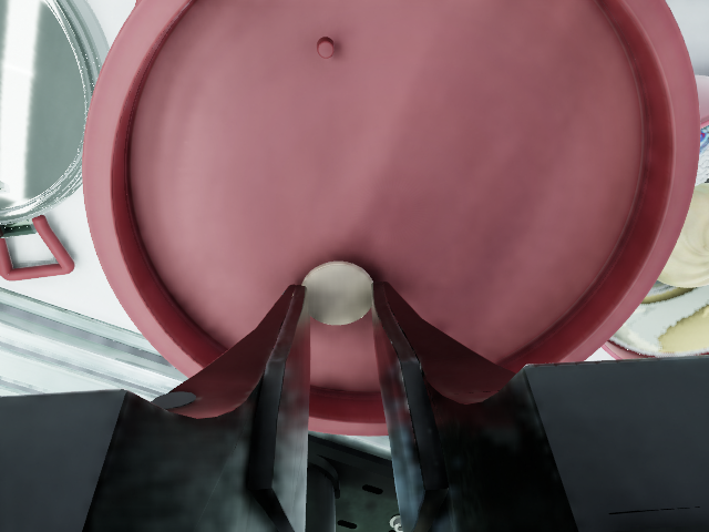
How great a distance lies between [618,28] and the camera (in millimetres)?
120

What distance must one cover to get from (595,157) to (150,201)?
115 millimetres

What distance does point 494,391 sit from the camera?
7.0 centimetres

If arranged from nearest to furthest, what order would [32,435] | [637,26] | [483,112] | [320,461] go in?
[32,435]
[637,26]
[483,112]
[320,461]

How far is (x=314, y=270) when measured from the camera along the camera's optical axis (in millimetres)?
144

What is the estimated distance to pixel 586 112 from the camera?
0.430ft

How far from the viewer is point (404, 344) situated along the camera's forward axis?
0.100 meters

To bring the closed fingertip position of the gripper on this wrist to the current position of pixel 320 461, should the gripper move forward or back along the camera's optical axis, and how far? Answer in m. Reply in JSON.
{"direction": "forward", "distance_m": 0.212}

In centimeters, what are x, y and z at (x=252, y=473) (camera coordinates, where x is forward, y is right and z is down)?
(8.1, -1.6, 3.2)

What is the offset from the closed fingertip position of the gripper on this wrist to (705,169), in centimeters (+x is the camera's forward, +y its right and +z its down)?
(11.2, 17.4, -5.0)

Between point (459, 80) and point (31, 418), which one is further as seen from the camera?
point (459, 80)

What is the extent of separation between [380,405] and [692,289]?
254mm

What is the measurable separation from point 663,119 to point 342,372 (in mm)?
113

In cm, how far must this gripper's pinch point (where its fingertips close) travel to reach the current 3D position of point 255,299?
2.6

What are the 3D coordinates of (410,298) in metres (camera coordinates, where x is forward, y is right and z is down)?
(0.158, 0.017, 0.010)

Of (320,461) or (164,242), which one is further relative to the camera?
(320,461)

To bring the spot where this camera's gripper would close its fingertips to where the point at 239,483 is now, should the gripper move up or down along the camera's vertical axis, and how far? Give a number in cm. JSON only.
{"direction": "down", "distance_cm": 2.7}

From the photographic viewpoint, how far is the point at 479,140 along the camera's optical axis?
13.3cm

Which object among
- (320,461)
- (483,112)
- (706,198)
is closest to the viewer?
(483,112)

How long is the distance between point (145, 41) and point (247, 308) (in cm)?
7.7

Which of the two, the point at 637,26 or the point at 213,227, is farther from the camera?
the point at 213,227

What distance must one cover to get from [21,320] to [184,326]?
23.0cm

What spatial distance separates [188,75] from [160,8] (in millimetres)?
20

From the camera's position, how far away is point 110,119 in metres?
0.112

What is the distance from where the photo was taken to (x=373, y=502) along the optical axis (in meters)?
0.385

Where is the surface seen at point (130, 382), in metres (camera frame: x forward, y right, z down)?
(0.350, -0.147, 0.077)

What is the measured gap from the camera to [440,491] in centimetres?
8.1
